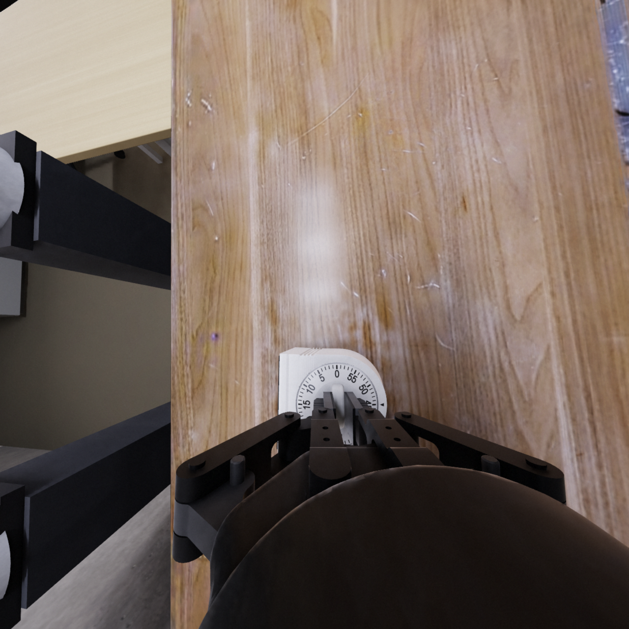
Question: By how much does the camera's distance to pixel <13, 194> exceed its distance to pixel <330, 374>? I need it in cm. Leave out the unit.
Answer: 12.3

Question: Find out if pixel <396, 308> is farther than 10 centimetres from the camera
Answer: Yep.

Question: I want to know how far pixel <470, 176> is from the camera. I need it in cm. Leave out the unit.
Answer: 20.1

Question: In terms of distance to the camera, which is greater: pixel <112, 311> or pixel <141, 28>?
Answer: pixel <112, 311>

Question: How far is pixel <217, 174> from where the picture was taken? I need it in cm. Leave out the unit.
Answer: 25.2

